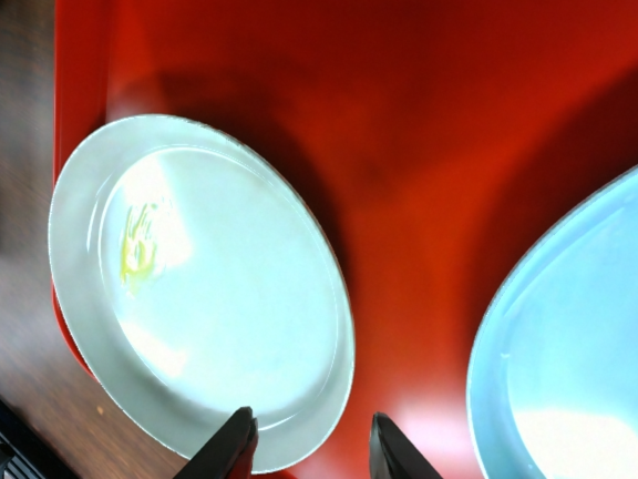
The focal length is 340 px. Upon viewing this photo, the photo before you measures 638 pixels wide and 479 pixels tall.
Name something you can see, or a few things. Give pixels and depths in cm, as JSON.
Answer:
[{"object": "white plate", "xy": [209, 288], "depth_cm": 17.5}]

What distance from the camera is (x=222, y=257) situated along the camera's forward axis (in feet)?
0.548

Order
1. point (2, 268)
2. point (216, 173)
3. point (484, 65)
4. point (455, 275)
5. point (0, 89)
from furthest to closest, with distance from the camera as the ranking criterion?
point (2, 268) > point (0, 89) > point (216, 173) > point (455, 275) > point (484, 65)

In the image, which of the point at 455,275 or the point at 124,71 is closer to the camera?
the point at 455,275

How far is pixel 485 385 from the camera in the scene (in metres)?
0.128

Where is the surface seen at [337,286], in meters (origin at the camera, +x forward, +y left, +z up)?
(0.145, -0.008, -0.020)

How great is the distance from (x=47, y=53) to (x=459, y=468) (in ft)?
0.991

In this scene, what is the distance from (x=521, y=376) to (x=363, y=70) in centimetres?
12.8

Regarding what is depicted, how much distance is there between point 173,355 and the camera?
0.200 metres

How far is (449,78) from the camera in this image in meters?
0.116

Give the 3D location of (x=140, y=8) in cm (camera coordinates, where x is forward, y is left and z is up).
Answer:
(15.2, 8.3, 10.7)

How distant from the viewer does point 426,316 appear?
14.0 centimetres

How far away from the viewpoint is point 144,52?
157 mm

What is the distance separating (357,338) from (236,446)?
0.306 ft

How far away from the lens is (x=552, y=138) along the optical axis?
110 mm

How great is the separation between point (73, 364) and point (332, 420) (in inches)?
9.15

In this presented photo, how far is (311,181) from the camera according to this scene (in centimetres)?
14.3

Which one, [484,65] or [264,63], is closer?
[484,65]
